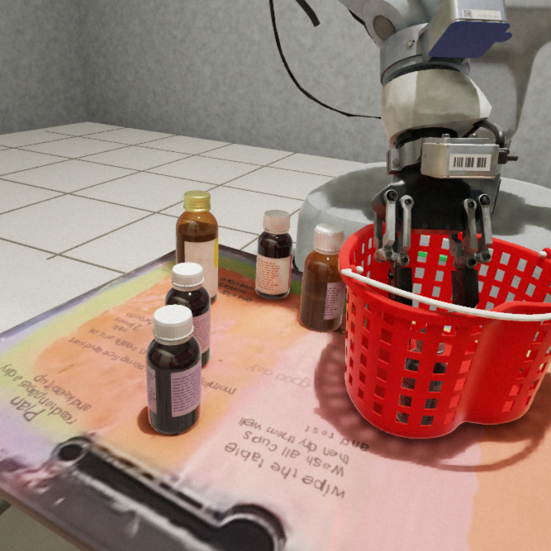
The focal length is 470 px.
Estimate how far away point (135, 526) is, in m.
0.297
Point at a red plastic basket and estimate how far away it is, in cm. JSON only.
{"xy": [510, 329], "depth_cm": 35.7}
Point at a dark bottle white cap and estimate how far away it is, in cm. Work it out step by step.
Location: (273, 274)
Endpoints: (272, 299), (275, 234)
Size in the image = √((275 - 272)² + (299 - 234)²) = 65 px
Physical size ≈ 8.3 cm
Distance from the camera = focal length · physical size / size in the image = 470 · 8.3 / 65 = 60.0 cm
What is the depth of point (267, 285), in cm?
57.5
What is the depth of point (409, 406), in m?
0.382
